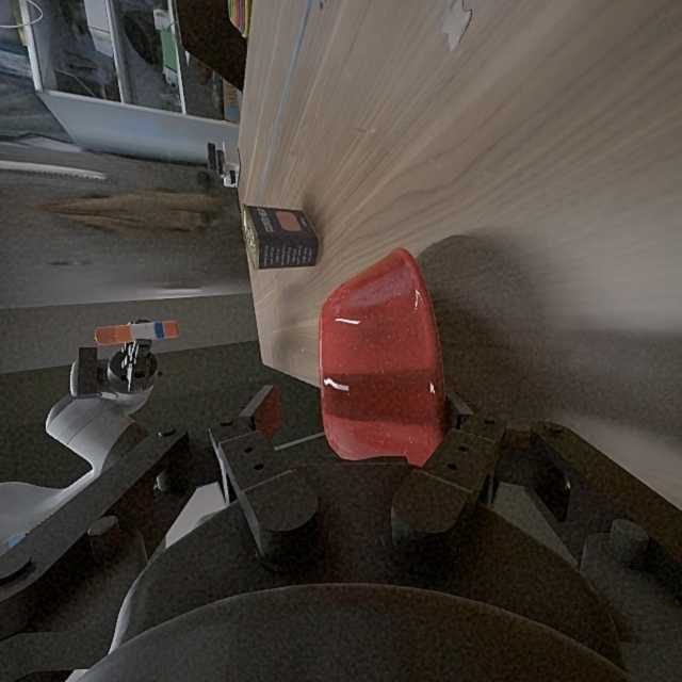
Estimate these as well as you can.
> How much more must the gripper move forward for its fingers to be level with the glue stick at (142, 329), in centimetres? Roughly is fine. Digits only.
27
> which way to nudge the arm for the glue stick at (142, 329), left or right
left
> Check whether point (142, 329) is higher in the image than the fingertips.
yes
